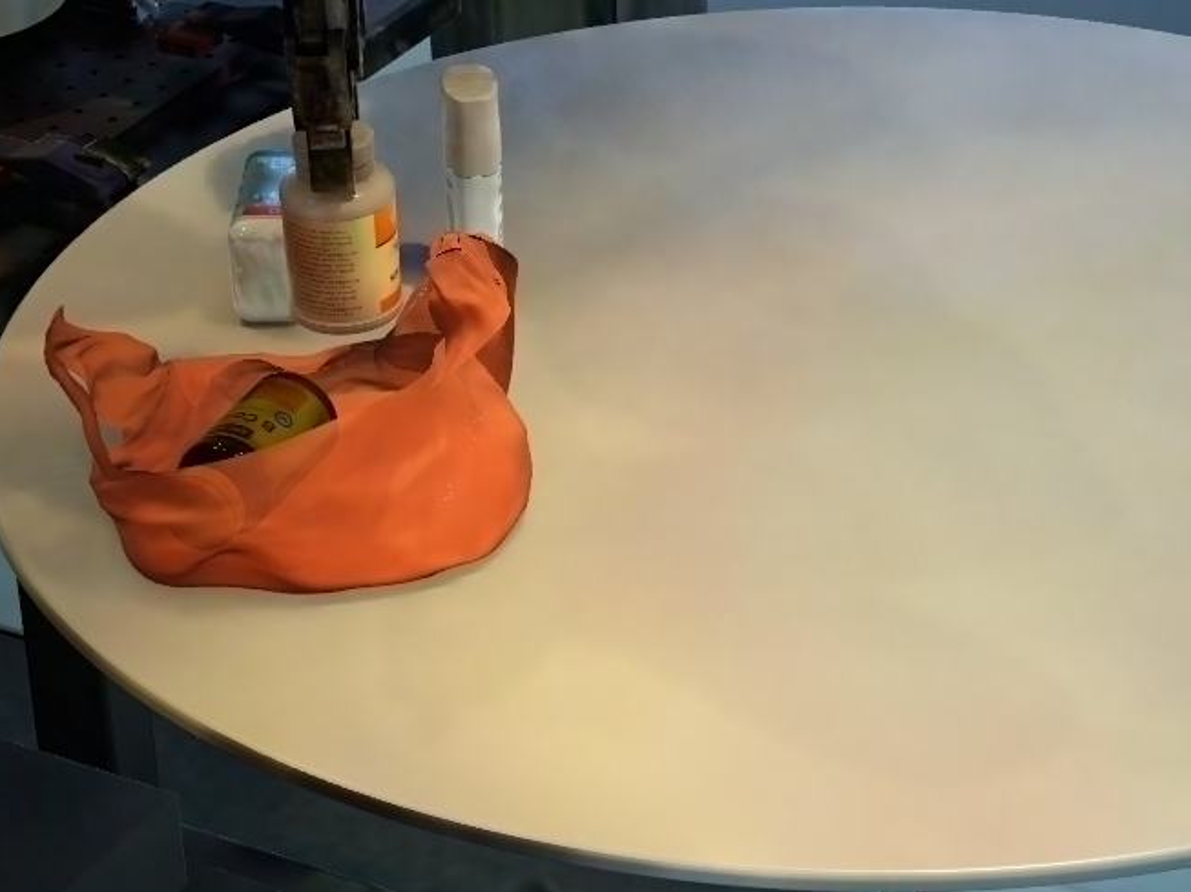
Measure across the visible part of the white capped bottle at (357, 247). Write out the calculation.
Actual size ≈ 5.5 cm
Edge pixels: (284, 253), (397, 245)
Size in the image = sqrt((397 - 284)^2 + (253 - 245)^2) = 113 px
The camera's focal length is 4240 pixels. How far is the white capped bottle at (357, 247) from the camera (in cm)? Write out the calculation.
Distance = focal length * actual size / size in the image = 4240 * 5.5 / 113 = 206.4 cm
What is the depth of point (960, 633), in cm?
196.1
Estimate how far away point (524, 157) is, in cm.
241.2
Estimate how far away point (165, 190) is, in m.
2.391
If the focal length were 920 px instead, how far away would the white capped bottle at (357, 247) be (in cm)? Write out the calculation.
Distance = focal length * actual size / size in the image = 920 * 5.5 / 113 = 44.8 cm
